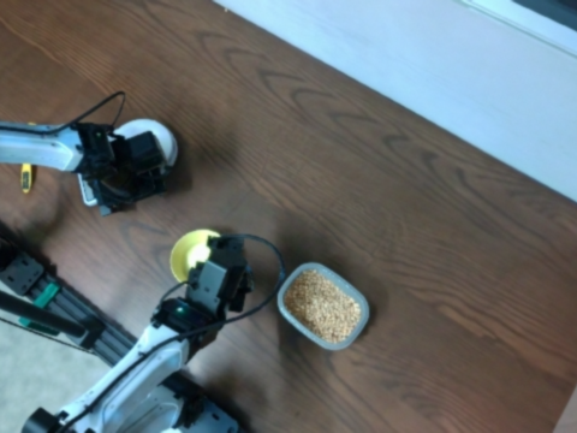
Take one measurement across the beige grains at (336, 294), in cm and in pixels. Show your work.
Physical size ≈ 5.8 cm
Edge pixels: (323, 283), (346, 303)
Size in the image = √((346 - 323)² + (303 - 283)²) = 30 px
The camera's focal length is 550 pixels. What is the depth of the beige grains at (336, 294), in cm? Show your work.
Distance = focal length · physical size / size in the image = 550 · 5.8 / 30 = 106.3 cm
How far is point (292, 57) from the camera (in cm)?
130.2
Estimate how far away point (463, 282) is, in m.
1.085
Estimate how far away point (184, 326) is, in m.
0.775
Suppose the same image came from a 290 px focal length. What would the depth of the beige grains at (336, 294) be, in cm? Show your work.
Distance = focal length · physical size / size in the image = 290 · 5.8 / 30 = 56.1 cm
